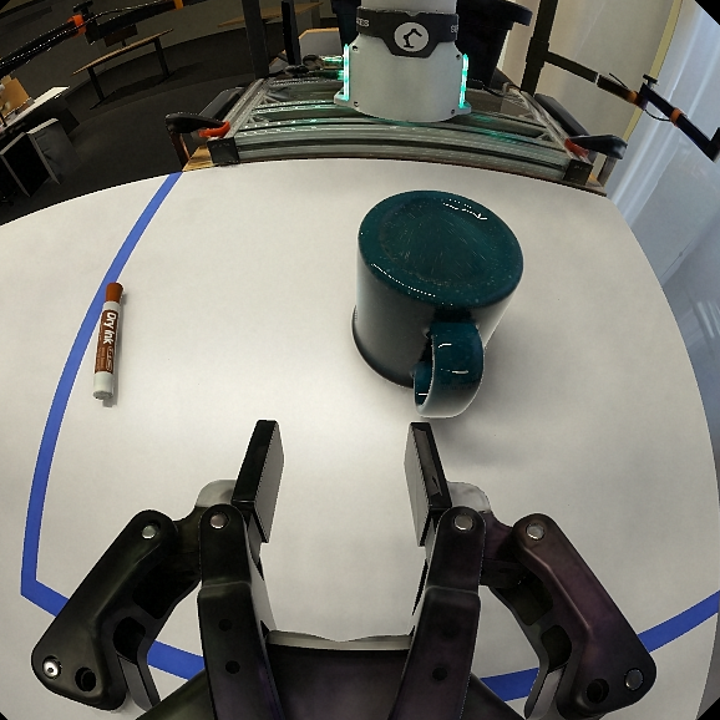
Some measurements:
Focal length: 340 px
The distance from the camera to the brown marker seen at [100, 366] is 22.1 cm.
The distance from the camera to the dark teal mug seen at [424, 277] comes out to 16.3 cm.
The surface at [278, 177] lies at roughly 35.3 cm from the camera.
